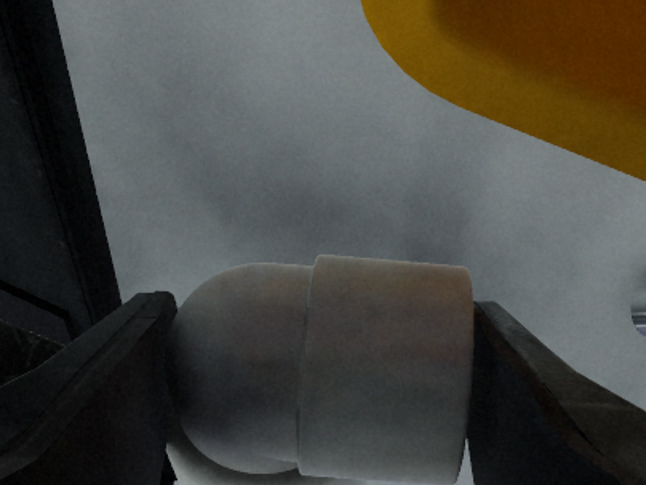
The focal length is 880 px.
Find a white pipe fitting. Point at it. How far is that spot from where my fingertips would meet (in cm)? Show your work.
Where the fingertips would meet: at (307, 289), depth ~ 13.9 cm
White pipe fitting: at (325, 405), depth ~ 11.9 cm
Ahead = object depth - fingertip depth = 11.9 - 13.9 = -2.0 cm
Right of the fingertips ~ 0.3 cm
Down from the fingertips ~ 1.5 cm
Total distance = sqrt(ahead**2 + right**2 + down**2) = sqrt((-2.0)**2 + 0.3**2 + 1.5**2) = 2.5 cm
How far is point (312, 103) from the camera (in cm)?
26.0
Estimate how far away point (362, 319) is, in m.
0.121
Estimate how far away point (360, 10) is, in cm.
22.4
